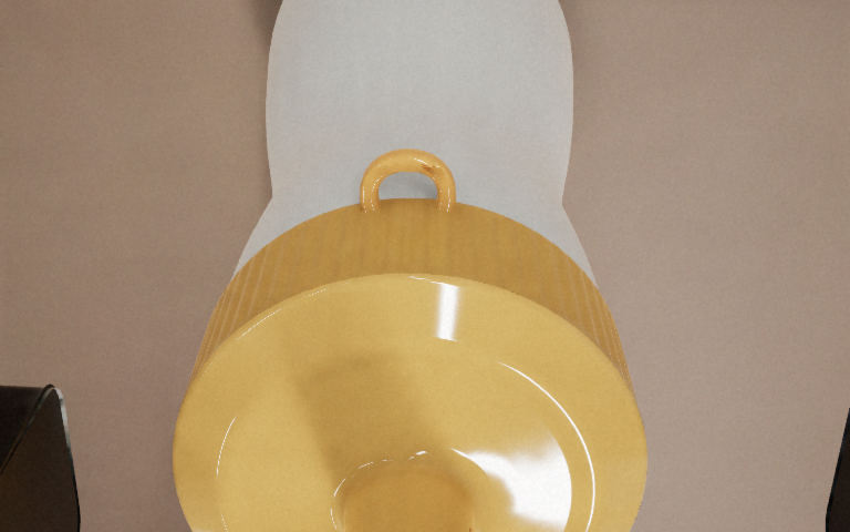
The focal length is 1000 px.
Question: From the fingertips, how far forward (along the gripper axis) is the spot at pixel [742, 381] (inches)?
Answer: 5.6 inches

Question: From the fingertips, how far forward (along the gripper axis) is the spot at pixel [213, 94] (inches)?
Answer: 5.6 inches

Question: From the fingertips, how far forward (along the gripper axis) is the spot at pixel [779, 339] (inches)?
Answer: 5.6 inches

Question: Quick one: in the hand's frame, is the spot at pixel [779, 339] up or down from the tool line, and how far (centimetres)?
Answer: down 8.1 centimetres

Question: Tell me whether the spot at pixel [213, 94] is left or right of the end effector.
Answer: left

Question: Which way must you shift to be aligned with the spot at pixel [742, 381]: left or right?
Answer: right

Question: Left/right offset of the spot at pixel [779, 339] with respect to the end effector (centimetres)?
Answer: right 9.6 centimetres

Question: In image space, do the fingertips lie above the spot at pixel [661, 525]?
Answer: yes

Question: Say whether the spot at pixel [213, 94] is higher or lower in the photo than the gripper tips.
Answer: higher

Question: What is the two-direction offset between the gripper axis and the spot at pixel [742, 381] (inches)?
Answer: right 3.4 inches, then down 3.8 inches

